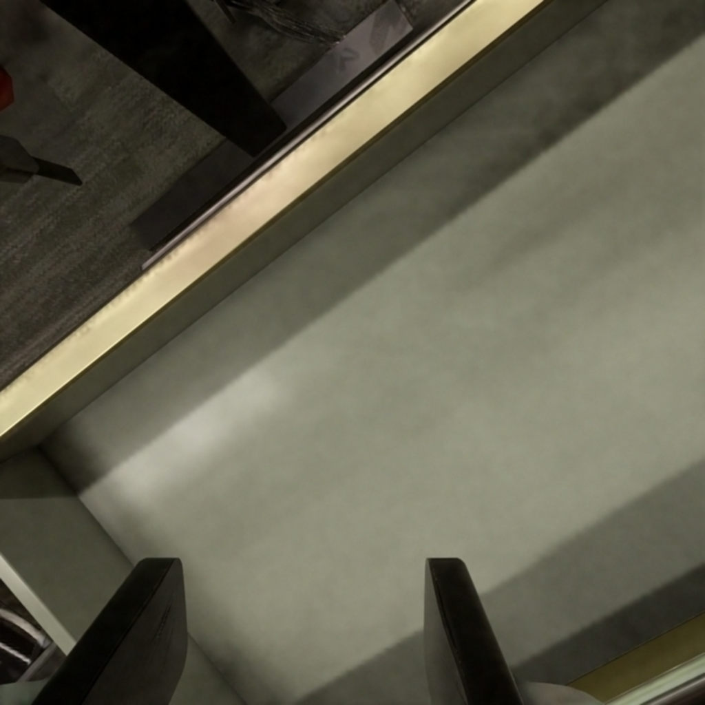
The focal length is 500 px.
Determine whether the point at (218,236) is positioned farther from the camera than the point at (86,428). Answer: Nope
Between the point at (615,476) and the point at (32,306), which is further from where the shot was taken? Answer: point at (32,306)
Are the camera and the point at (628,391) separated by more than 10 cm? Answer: Yep
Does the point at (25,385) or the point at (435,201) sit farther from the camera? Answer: point at (435,201)
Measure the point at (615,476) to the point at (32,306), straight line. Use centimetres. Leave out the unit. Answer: 113.8
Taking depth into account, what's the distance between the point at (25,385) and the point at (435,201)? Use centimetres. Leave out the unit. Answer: 21.0
